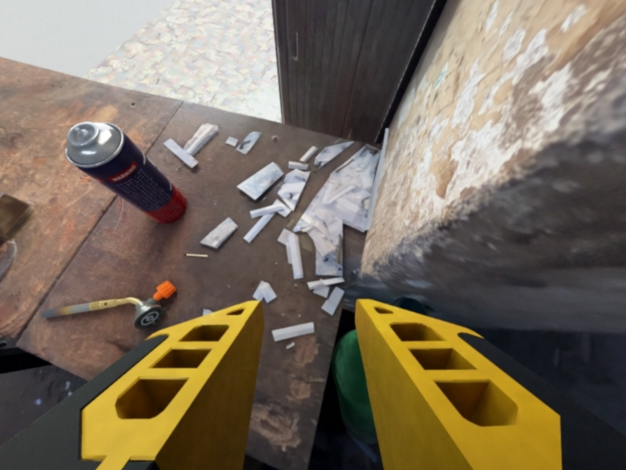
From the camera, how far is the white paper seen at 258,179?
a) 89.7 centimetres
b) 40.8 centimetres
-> b
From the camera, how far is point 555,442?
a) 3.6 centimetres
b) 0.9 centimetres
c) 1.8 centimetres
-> a
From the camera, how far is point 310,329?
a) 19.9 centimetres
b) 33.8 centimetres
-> b
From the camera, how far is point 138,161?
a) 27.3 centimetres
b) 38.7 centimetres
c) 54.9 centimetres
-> a
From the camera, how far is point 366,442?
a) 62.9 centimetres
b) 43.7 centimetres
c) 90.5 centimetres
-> b
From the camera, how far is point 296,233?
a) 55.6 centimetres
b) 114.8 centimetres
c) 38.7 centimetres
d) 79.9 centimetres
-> c
